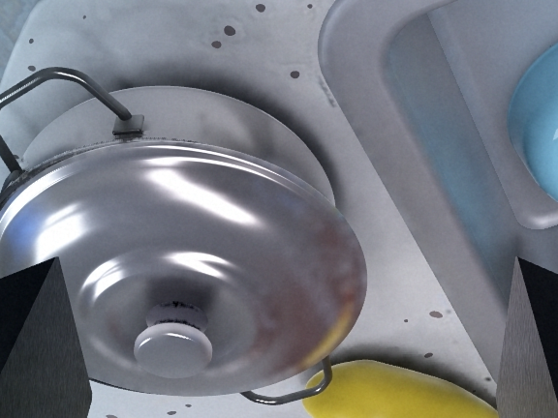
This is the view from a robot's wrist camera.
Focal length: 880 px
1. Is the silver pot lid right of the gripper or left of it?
left
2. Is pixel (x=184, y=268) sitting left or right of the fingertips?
left
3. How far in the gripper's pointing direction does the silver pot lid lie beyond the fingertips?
0.080 meters
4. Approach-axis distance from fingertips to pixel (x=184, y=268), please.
0.078 meters
